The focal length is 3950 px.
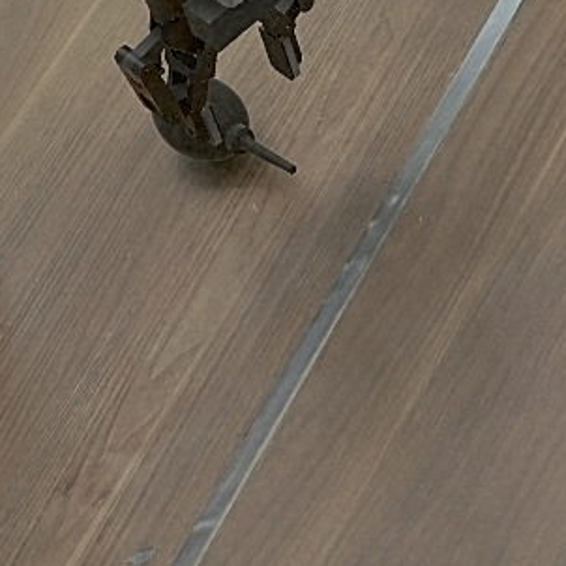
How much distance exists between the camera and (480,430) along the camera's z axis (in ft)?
7.367

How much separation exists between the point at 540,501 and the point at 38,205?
0.556 meters

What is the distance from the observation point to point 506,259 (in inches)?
92.63

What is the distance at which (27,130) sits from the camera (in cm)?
268.6

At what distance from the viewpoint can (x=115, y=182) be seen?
259.2 centimetres

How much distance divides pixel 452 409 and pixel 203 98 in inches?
10.86

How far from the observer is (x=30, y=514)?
2.366 metres

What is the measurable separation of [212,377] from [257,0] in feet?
0.792

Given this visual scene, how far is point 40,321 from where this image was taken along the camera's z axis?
8.238 ft

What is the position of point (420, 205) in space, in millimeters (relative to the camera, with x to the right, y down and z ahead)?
(85, -48, 2430)

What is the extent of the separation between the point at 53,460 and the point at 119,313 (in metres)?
0.127

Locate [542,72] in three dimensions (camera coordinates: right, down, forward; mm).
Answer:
(163, -132, 2480)

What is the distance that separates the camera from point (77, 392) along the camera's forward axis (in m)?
2.437

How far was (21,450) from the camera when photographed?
2417mm

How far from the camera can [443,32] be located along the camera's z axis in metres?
2.560

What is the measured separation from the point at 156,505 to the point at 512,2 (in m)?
0.447

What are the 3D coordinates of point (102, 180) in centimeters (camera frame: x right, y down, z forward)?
(-11.9, -6.7, 260.1)
